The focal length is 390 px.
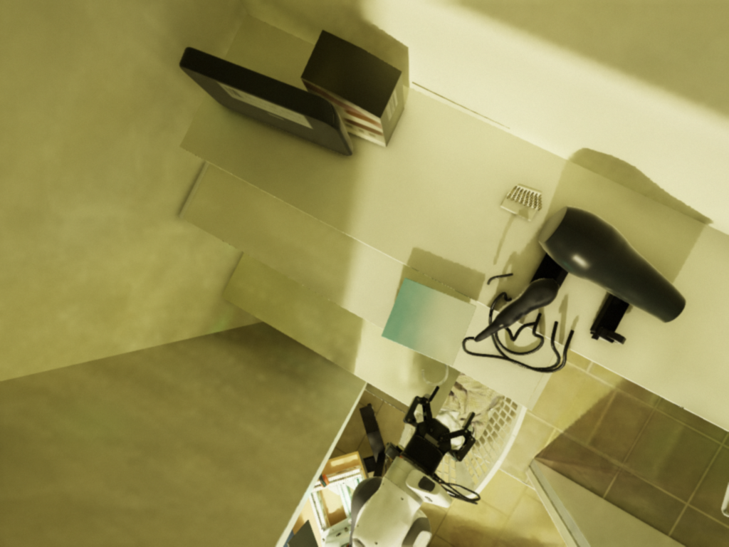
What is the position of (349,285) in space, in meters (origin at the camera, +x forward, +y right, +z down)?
(0.798, -0.031, 0.024)

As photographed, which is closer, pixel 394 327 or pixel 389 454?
pixel 394 327

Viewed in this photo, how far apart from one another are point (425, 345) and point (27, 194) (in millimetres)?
631

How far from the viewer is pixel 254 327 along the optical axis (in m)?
1.621

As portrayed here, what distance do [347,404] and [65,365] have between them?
823 mm

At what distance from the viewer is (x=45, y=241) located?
0.604 meters

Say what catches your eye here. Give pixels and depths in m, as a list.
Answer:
- brush [517,203]: 0.667 m
- white laundry basket [462,479]: 1.754 m
- small carton [369,113]: 0.581 m
- black rounded slab [302,119]: 0.600 m

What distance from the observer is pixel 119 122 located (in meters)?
0.620

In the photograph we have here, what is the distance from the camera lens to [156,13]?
58.8 centimetres

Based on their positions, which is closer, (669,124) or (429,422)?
(669,124)

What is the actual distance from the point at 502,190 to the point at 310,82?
14.19 inches

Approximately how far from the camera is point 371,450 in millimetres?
2352

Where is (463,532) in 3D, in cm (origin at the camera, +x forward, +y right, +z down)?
(226.4, 57.0, 149.7)

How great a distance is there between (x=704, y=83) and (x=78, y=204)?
83.3cm

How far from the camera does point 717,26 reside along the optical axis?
33.1cm

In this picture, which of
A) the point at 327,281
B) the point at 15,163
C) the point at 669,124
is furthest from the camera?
the point at 327,281

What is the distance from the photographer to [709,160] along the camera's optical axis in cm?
48.9

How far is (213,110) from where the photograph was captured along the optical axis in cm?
75.3
